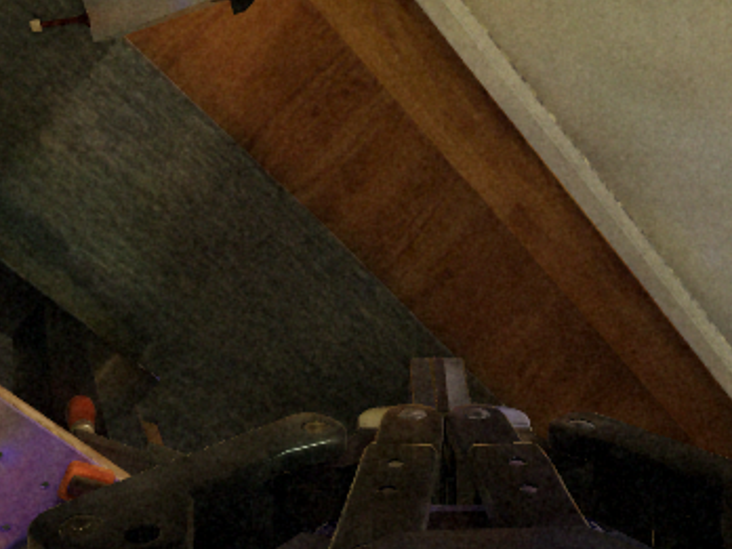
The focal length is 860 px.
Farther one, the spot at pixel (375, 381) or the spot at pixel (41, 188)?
the spot at pixel (375, 381)
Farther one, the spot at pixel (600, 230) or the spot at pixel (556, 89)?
the spot at pixel (600, 230)
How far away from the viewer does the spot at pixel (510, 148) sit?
1.57 metres
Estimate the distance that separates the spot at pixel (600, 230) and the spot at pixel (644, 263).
0.11 metres
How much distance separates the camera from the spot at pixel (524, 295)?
1.65 metres
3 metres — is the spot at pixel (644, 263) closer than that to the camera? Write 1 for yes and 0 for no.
1
